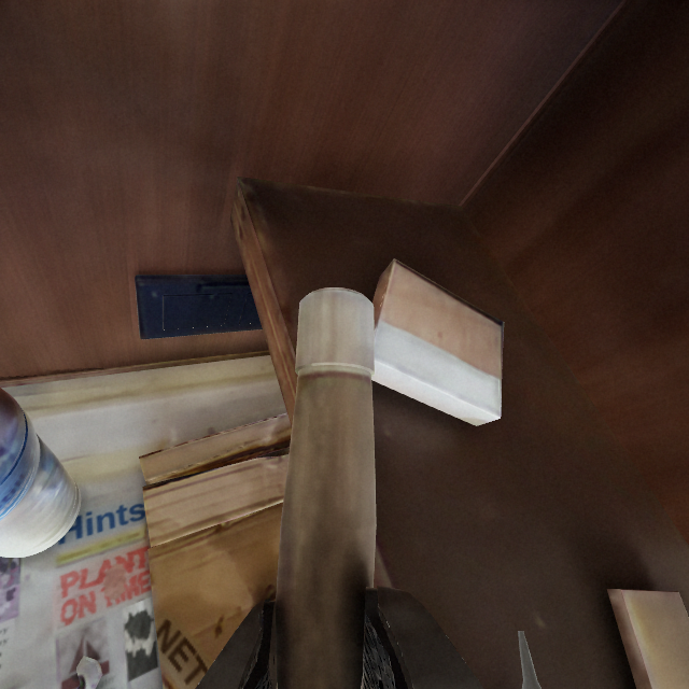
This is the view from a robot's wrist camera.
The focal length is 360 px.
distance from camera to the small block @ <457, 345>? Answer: 6.8 inches
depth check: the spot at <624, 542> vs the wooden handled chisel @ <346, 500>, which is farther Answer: the spot at <624, 542>
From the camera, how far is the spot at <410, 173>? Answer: 10.3 inches
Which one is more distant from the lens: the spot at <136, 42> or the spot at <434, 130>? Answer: the spot at <434, 130>
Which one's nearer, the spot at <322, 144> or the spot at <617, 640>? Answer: the spot at <617, 640>
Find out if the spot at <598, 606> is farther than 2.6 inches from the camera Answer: yes
